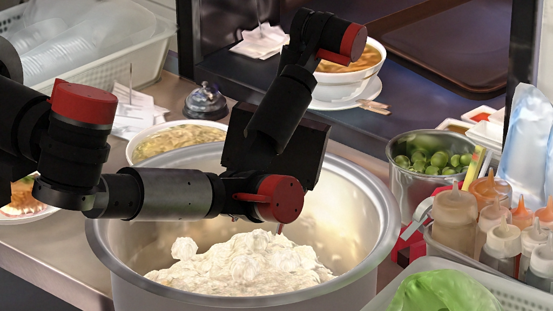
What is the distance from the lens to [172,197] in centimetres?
206.3

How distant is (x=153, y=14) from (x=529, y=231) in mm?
1009

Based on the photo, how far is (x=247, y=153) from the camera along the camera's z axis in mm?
2244

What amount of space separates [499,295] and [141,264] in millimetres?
559

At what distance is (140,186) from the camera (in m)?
2.036

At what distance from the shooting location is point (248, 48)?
10.475 ft

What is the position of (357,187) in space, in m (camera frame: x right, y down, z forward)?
(0.121, 0.047, 2.512)

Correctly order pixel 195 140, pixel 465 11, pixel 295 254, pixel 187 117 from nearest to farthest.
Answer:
pixel 295 254, pixel 195 140, pixel 187 117, pixel 465 11

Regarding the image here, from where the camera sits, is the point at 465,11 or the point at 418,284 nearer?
the point at 418,284

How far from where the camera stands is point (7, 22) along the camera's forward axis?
10.438ft

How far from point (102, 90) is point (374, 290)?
622 millimetres

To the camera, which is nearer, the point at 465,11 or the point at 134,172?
the point at 134,172

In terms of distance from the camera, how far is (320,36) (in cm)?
232.2

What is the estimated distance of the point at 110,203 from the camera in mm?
2004

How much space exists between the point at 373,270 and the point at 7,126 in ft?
2.102

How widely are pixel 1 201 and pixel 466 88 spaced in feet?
3.535

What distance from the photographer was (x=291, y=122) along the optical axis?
2.271m

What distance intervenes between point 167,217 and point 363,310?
377mm

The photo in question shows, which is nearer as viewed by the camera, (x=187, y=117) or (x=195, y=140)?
(x=195, y=140)

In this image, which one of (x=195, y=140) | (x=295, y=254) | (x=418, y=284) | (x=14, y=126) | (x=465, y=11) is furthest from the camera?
(x=465, y=11)

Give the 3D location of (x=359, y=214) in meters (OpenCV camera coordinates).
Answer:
(0.125, 0.088, 2.518)

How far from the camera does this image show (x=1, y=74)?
82.57 inches

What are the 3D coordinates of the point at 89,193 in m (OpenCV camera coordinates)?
(-0.219, 0.044, 1.974)
